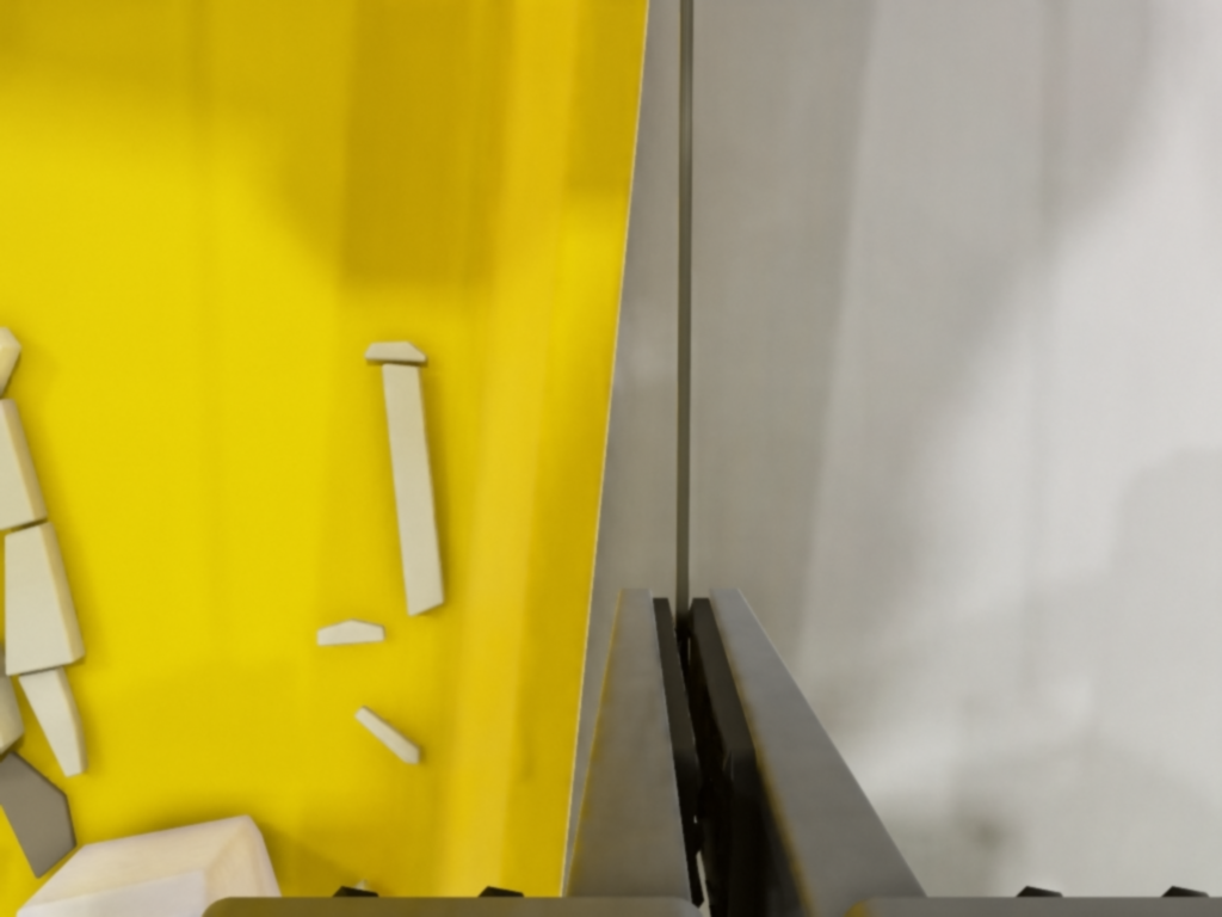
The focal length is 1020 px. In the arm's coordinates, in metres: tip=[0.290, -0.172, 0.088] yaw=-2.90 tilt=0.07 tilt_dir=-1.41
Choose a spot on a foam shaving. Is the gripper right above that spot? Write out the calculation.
Foam shaving: at (392, 737)
Going straight down, the gripper lands at: (654, 574)
Gap right in the image ≈ -0.049 m
Gap up in the image ≈ -0.030 m
Image right, in the arm's axes = (cos(yaw), sin(yaw)) = (cos(-2.90), sin(-2.90)) = (-0.971, -0.239)
Image up, in the arm's axes = (-sin(yaw), cos(yaw)) = (0.239, -0.971)
Move = gap right * image right + gap up * image up = -0.049 * (-0.971, -0.239) + (-0.030) * (0.239, -0.971) = (0.040, 0.041) m
New position = tip + move = (0.290, -0.172) + (0.040, 0.041) = (0.330, -0.131) m
Distance to move = sqrt(0.040^2 + 0.041^2) = 0.057 m
Lined up (within 0.02 m)? 0.057 >= 0.02, so no
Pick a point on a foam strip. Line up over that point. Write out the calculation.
Foam strip: at (35, 597)
Going straight down, the gripper lands at: (654, 574)
Gap right in the image ≈ -0.113 m
Gap up in the image ≈ -0.003 m
Image right, in the arm's axes = (cos(yaw), sin(yaw)) = (cos(-2.90), sin(-2.90)) = (-0.971, -0.239)
Image up, in the arm's axes = (-sin(yaw), cos(yaw)) = (0.239, -0.971)
Move = gap right * image right + gap up * image up = -0.113 * (-0.971, -0.239) + (-0.003) * (0.239, -0.971) = (0.109, 0.030) m
New position = tip + move = (0.290, -0.172) + (0.109, 0.030) = (0.399, -0.142) m
Distance to move = sqrt(0.109^2 + 0.030^2) = 0.113 m
Lined up before moving (within 0.02 m)? 0.113 >= 0.02, so no
